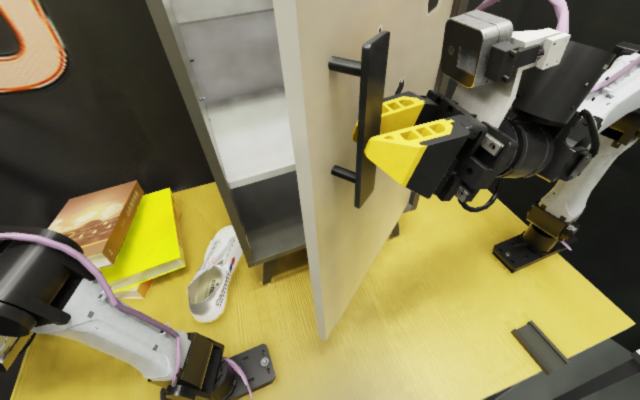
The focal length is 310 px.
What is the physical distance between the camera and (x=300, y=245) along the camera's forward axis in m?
0.644

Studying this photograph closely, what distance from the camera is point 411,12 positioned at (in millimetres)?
307

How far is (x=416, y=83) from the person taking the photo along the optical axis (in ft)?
1.350

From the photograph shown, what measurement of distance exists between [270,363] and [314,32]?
0.575 metres

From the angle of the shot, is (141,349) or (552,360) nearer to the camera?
(141,349)

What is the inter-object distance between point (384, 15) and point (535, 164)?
0.641 feet

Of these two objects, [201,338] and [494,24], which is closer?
[494,24]

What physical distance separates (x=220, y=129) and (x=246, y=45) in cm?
18.8

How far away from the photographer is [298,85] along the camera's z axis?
0.197m

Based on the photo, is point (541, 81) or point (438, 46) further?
point (438, 46)

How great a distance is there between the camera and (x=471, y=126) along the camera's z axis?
0.224 m

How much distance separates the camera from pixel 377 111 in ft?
0.740

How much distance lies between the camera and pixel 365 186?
26.5 centimetres

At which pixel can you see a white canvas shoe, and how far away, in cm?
(205, 283), 72.9 cm

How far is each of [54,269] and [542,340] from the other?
792 mm

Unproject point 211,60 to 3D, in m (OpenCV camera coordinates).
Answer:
(-0.222, -0.285, 0.634)

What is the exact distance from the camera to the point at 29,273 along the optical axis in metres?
0.301

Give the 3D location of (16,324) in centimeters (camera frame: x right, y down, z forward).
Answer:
(-28.0, 11.5, 28.6)
